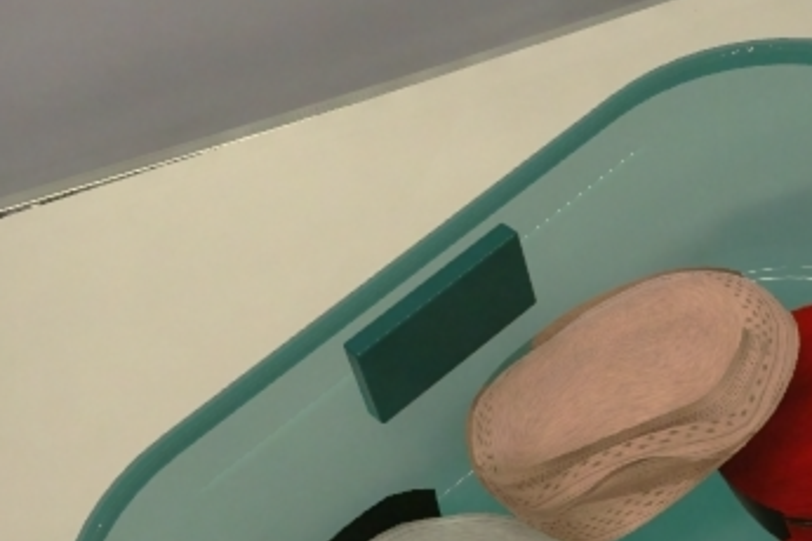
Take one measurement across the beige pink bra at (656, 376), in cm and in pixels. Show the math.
Real size ≈ 11.8 cm
Edges: (502, 505), (764, 287)
Apparent size = sqrt((764 - 502)^2 + (505 - 287)^2) = 341 px
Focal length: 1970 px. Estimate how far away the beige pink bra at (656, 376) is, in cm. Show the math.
Depth = focal length * real size / apparent size = 1970 * 11.8 / 341 = 68.2 cm
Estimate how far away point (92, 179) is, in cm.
92.7
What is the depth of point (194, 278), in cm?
83.3
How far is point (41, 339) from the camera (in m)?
0.82
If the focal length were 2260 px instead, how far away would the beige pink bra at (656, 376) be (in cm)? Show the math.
Depth = focal length * real size / apparent size = 2260 * 11.8 / 341 = 78.2 cm
